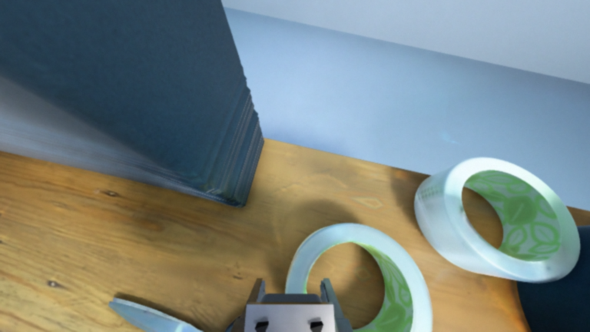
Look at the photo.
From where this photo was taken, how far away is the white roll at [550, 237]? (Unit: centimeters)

14.9cm from the camera.

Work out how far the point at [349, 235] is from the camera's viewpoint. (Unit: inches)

The point at [349, 235] sits about 5.6in away.

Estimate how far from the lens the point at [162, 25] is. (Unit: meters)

Its depth is about 0.064m.

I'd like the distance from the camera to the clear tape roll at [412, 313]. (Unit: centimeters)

That's 12.4cm.

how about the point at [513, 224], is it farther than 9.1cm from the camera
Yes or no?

Yes.

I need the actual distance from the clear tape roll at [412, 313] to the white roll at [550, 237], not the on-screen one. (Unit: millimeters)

roughly 143mm

